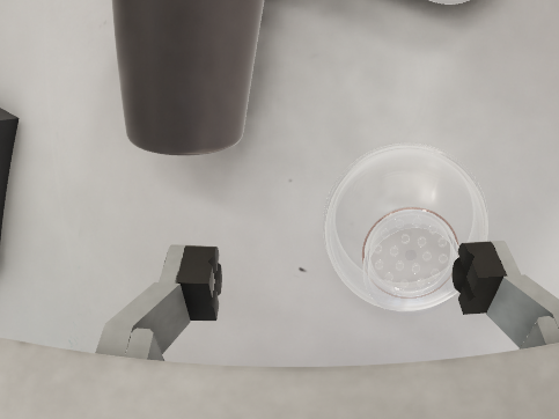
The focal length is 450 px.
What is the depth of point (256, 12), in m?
0.194
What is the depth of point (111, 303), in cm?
29.2
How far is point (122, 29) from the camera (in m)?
0.181
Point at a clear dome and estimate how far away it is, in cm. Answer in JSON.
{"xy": [355, 223], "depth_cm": 19.6}
